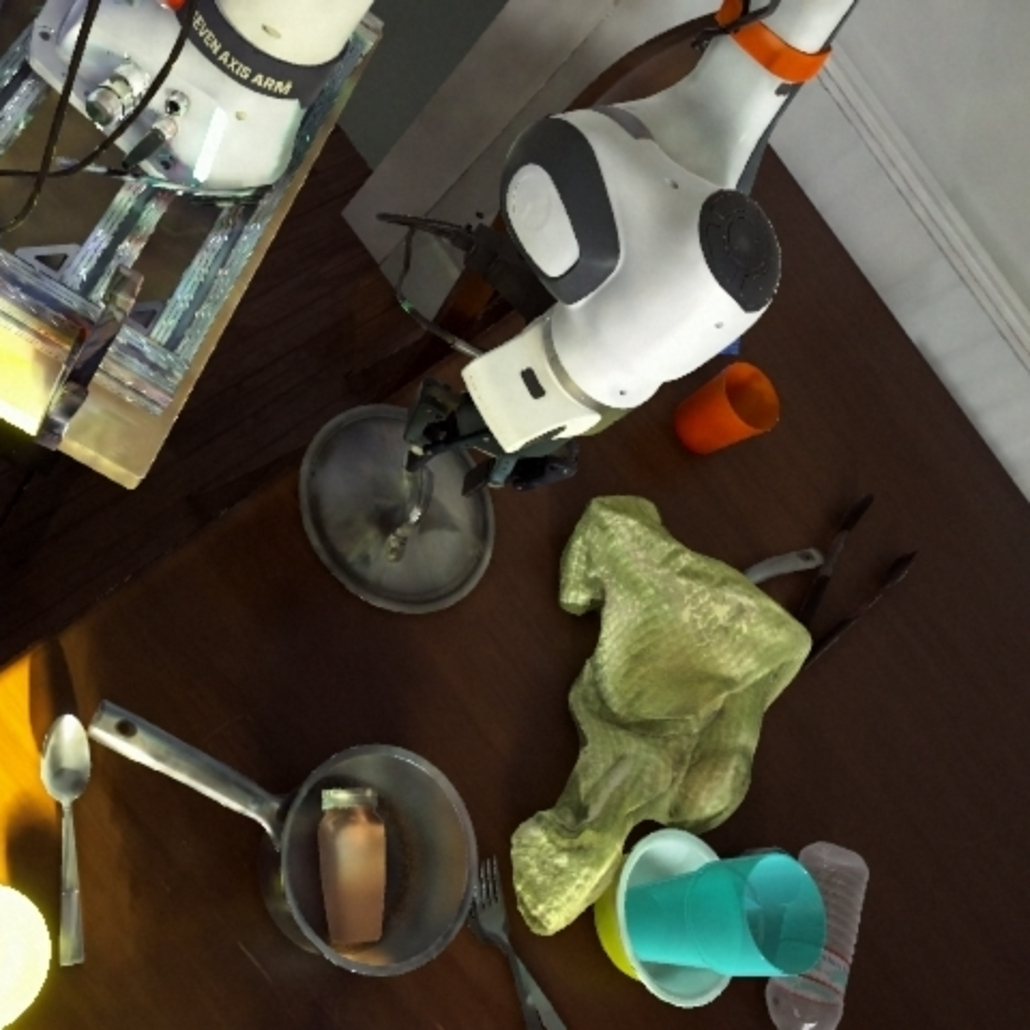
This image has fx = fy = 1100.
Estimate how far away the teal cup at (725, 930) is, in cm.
79.4
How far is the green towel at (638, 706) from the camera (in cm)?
99.4
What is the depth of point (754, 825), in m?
1.050
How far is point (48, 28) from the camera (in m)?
0.869
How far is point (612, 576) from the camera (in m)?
0.994
